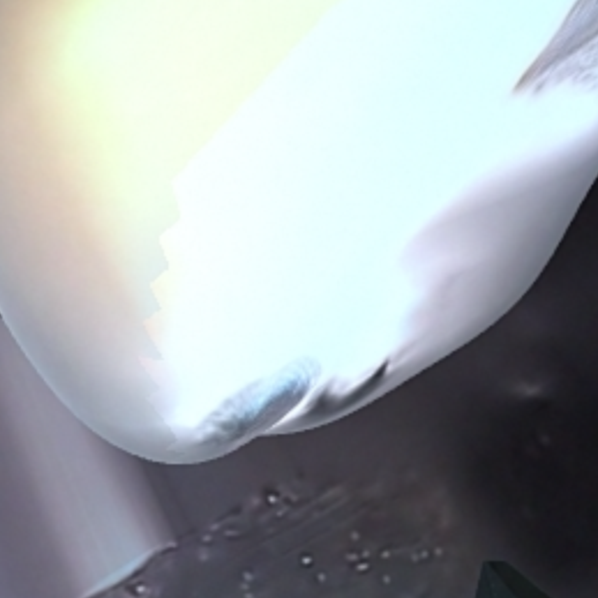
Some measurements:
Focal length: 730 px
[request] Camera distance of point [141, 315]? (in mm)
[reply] 325 millimeters
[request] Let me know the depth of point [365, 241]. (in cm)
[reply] 37.5 centimeters
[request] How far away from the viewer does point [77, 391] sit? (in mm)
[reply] 400 millimeters
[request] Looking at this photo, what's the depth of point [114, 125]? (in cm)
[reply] 25.2 centimeters
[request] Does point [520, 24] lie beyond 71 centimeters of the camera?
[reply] no
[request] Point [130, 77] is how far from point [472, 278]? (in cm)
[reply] 41.3 centimeters
